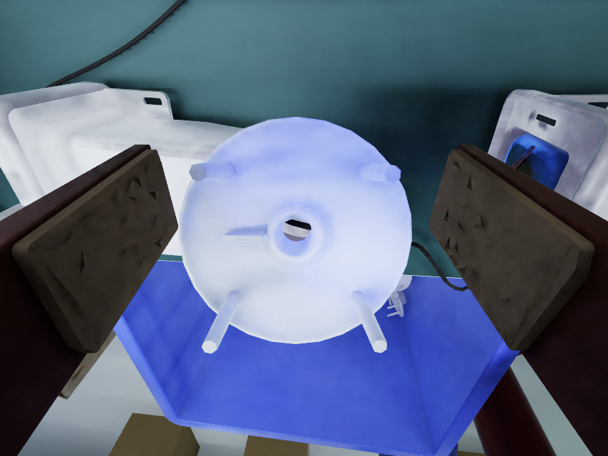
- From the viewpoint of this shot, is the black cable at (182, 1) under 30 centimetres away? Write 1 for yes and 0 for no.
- 1
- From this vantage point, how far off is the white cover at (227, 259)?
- 11.4 centimetres
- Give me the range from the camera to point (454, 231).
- 6.6 centimetres
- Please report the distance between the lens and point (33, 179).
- 11.6 centimetres
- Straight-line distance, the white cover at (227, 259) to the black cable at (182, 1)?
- 11.8 centimetres
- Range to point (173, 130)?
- 13.5 centimetres
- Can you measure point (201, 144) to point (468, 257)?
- 10.6 centimetres
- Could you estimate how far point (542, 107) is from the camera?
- 11.7 centimetres
